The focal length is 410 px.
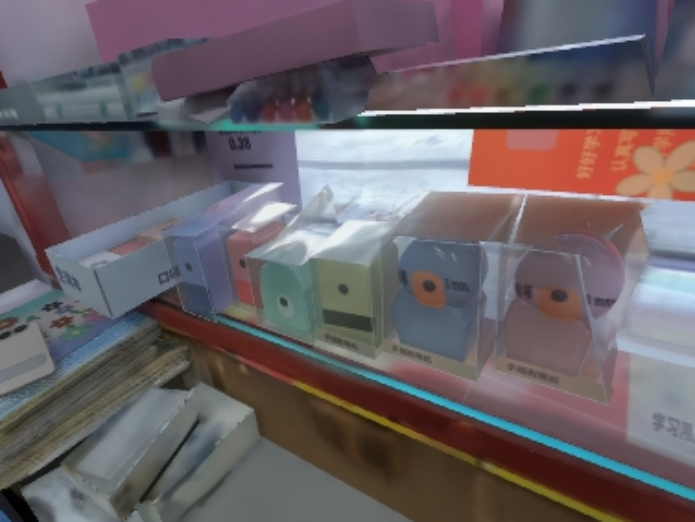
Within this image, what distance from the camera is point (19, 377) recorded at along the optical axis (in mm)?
429

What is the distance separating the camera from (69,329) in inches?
21.25

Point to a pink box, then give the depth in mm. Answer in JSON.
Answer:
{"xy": [353, 34], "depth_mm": 216}

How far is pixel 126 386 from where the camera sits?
52.5 cm

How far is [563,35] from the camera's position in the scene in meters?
0.265

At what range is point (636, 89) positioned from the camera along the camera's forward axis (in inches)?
7.86

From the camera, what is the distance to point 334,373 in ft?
1.168

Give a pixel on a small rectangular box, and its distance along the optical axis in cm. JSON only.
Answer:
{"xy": [135, 432], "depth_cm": 46.6}

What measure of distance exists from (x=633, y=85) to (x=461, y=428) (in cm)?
22.8

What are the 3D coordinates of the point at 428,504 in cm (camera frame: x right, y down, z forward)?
(9.0, 29.7, 46.6)

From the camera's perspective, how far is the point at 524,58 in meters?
0.214

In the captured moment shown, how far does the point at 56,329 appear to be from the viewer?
0.541 meters

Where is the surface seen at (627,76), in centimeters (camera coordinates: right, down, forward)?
(11.2, -7.1, 20.0)

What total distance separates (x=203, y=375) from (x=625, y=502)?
1.856ft

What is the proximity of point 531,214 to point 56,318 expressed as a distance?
0.648m
